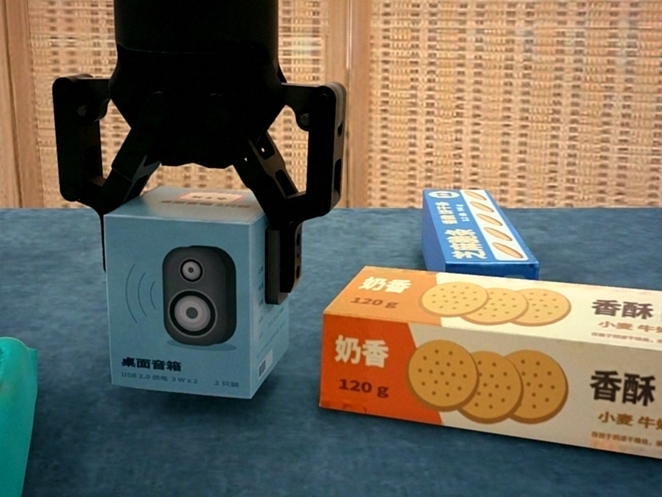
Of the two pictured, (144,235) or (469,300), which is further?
(469,300)

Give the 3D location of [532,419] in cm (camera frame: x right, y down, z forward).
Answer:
(9.1, 7.7, 45.9)

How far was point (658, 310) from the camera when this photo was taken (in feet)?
1.60

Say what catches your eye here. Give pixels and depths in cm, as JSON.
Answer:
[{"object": "small light blue box", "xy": [188, 289], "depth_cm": 46.1}]

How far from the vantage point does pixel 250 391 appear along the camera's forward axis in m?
0.47

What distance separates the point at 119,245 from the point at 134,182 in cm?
3.5

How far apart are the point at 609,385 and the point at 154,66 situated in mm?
249

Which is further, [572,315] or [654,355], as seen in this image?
[572,315]

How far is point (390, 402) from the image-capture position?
18.90 inches

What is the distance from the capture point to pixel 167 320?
1.532 ft

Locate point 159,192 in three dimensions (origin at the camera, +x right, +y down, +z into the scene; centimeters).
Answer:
(-8.6, -2.8, 50.9)

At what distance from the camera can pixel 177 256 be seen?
0.46 meters

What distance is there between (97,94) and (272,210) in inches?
3.99

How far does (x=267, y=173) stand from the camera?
18.06 inches

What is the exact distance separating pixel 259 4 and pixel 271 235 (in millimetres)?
104

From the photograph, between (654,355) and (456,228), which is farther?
(456,228)

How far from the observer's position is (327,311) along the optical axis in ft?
1.58

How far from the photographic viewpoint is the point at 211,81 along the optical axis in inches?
18.04
